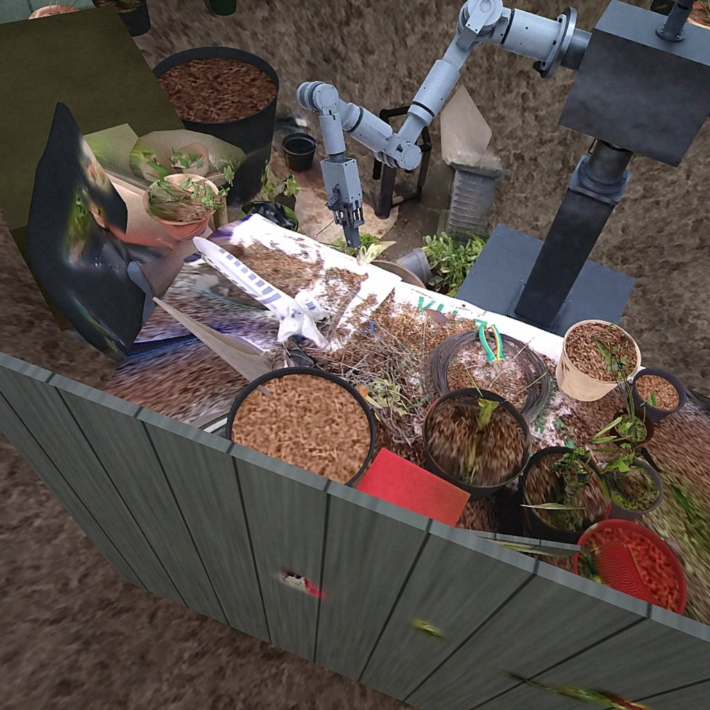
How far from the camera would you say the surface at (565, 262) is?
6.7 feet

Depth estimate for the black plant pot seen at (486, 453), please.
4.6 feet

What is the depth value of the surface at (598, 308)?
7.8 feet

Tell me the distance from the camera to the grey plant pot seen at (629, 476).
4.8 feet

